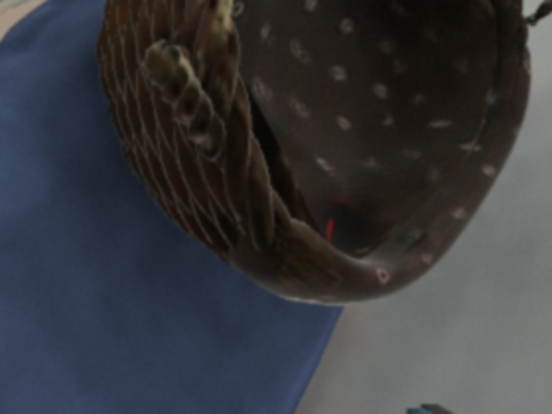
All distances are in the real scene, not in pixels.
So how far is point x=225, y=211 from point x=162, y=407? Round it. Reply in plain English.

It's about 4 inches.

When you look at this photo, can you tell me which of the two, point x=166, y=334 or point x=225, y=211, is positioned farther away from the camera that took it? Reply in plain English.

Point x=166, y=334 is the farther one.

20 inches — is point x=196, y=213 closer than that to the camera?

yep

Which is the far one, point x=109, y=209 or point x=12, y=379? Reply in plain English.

Point x=109, y=209 is farther.

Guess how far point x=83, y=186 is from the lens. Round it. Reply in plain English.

I'd say 14 inches.

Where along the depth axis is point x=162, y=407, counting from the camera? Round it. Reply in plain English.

15 inches or so.

